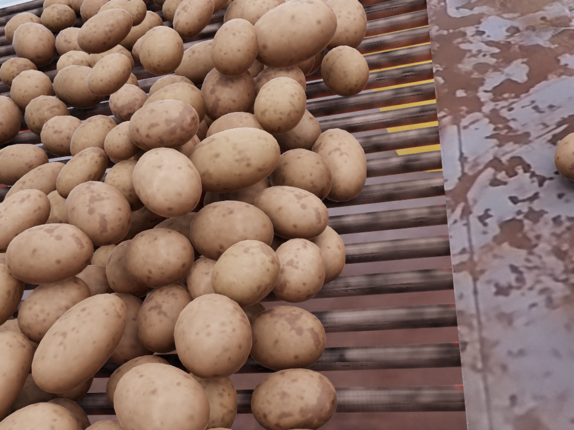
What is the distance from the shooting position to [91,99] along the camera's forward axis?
2.457 feet

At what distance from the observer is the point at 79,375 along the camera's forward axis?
16.18 inches

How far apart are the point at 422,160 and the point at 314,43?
14.6cm

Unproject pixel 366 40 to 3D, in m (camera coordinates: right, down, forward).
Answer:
(0.092, -0.203, 0.699)

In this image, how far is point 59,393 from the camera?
47.4 cm

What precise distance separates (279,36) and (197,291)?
0.781 ft

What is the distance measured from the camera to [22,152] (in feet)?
2.245

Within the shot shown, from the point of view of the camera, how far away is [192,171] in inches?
18.09

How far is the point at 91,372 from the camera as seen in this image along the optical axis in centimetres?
41.8

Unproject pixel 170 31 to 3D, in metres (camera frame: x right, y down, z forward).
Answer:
(-0.105, -0.166, 0.545)

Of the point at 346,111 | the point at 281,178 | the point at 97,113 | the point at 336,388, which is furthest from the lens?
the point at 97,113

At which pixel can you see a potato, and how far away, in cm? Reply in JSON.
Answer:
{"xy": [295, 389], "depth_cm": 40.5}

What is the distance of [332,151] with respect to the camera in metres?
0.546

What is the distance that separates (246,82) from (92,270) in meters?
0.221

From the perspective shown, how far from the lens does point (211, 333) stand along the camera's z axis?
1.279 feet

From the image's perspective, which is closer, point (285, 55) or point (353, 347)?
point (353, 347)

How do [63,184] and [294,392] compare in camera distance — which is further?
[63,184]

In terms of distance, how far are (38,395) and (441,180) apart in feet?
1.250
